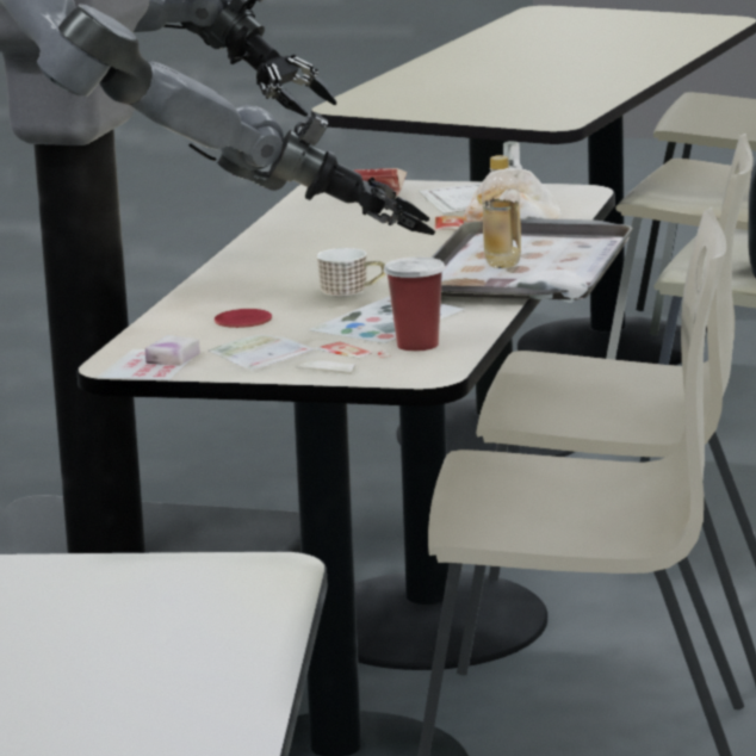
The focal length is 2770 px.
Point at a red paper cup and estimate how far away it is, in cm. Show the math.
Location: (423, 295)
Edge pixels: (414, 277), (418, 350)
Span in the image = √((418 - 414)² + (350 - 277)²) = 73 px
Physical span ≈ 11.3 cm
Depth = focal length × physical span / span in the image = 2770 × 11.3 / 73 = 428.8 cm
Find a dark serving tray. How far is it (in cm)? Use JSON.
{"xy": [594, 230], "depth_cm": 465.7}
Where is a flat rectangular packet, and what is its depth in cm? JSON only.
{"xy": [258, 348], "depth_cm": 410.6}
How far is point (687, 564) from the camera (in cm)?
452.3
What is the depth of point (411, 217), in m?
4.166
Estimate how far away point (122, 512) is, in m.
4.595
